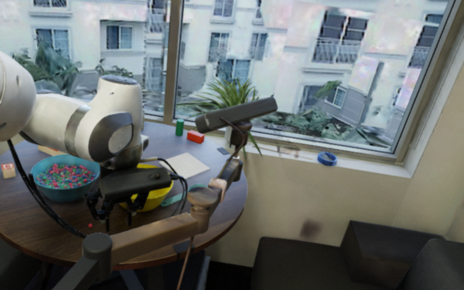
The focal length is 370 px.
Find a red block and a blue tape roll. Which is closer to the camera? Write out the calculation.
Red block: at (200, 137), depth ≈ 138.5 cm
Blue tape roll: at (335, 160), depth ≈ 182.3 cm
Comparison: 138.5 < 182.3
Closer to the camera: red block
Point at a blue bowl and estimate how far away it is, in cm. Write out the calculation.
Position in the image: (93, 166)
Endpoints: (31, 169), (92, 186)
Apparent size = √((92 − 31)² + (186 − 169)²) = 63 px
Actual size ≈ 16.8 cm
Depth = focal length × actual size ÷ apparent size = 370 × 16.8 ÷ 63 = 98.7 cm
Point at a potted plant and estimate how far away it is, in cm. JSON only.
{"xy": [234, 99], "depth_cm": 171.7}
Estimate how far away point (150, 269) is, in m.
1.086
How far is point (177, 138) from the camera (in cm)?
141.6
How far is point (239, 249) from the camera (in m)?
2.125
